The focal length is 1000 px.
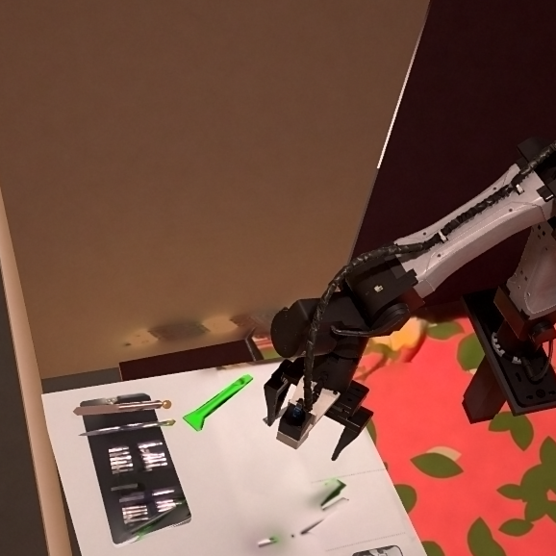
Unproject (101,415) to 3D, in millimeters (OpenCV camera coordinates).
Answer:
(-250, 195, 1402)

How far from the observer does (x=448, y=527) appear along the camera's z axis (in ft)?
5.172

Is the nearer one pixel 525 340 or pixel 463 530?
pixel 525 340

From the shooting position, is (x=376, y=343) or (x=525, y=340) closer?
(x=525, y=340)

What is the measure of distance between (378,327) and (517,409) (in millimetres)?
396

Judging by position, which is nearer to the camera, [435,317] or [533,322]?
[533,322]

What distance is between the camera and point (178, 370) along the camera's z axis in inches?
66.46

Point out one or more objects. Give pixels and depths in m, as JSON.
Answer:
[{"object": "black screwdriver bit case", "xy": [150, 500], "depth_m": 1.336}]

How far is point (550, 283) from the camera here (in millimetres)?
1329

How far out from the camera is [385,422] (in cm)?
167.3

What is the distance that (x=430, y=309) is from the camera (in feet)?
5.946

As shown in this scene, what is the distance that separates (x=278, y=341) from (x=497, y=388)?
1.753 ft

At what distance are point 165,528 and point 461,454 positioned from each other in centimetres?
56.0

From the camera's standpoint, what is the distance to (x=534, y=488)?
163.3 cm

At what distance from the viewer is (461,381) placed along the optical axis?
173.7 cm

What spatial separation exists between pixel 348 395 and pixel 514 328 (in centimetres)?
29.6

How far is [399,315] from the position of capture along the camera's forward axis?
115.2cm

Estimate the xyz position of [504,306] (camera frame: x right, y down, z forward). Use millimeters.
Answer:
(313, 40, 1420)
